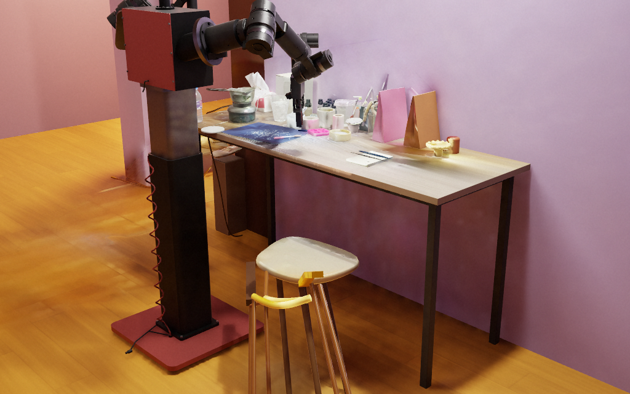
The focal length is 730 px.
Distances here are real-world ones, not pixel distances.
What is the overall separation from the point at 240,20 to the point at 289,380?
1.26 meters

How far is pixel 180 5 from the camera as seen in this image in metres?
3.22

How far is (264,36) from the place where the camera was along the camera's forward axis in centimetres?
237.1

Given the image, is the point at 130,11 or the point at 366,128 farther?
the point at 366,128

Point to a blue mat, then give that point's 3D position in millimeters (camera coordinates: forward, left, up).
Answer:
(253, 132), at (3176, 265, 281)

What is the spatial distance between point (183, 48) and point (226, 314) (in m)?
1.19

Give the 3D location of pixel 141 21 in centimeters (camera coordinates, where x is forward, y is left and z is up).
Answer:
(261.5, 61.9, 62.3)

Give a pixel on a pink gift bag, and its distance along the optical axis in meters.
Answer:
[385,131], 3.003 meters

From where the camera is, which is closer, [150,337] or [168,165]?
[168,165]

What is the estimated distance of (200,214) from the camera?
2.87 meters

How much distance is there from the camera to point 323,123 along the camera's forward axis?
3.24 m

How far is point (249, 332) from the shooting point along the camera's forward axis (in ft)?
8.51

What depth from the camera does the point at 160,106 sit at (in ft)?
8.79

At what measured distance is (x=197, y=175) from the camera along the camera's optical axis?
2.81m

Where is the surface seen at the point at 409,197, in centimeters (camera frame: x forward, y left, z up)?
(252.5, -32.5, -0.1)

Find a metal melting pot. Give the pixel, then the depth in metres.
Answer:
[240,98], 3.307 metres

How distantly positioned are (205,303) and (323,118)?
0.94m

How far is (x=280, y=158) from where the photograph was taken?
2.99 meters

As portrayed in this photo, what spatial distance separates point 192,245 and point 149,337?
427mm

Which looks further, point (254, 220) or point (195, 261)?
point (254, 220)

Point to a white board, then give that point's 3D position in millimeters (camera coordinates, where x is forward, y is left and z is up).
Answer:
[362, 160], at (2726, -175, 134)

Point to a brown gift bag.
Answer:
(426, 102)
